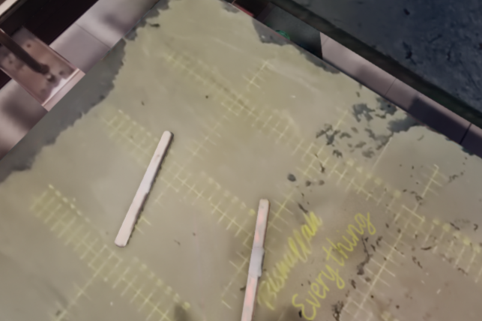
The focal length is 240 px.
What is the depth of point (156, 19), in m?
0.295
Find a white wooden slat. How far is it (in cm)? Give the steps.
Position in the image: (159, 151)
Edge pixels: (118, 246), (170, 132)
Apparent size = sqrt((170 - 118)^2 + (246 - 132)^2) = 125 px
True size: about 12.3 cm
Distance from the camera = focal length * true size / apparent size = 240 * 12.3 / 125 = 23.6 cm
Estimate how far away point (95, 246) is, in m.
0.232
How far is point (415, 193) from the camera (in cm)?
24.2
